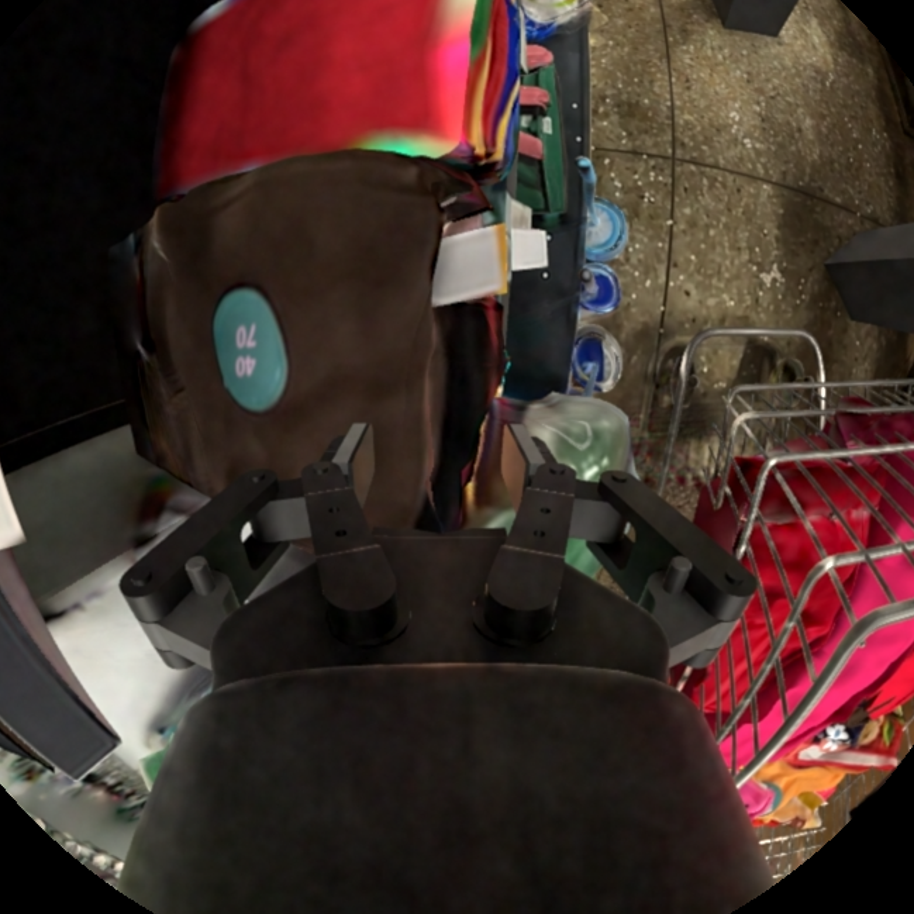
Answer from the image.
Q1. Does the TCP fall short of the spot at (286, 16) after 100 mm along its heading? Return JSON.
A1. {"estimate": true}

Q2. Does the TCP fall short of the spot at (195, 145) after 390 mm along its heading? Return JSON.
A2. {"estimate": false}

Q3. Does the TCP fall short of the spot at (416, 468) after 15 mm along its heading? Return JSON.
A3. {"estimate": true}

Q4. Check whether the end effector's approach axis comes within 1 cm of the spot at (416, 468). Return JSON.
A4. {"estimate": false}

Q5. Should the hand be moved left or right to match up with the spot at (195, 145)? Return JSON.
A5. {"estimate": "left"}

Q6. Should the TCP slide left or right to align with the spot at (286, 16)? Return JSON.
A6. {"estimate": "left"}

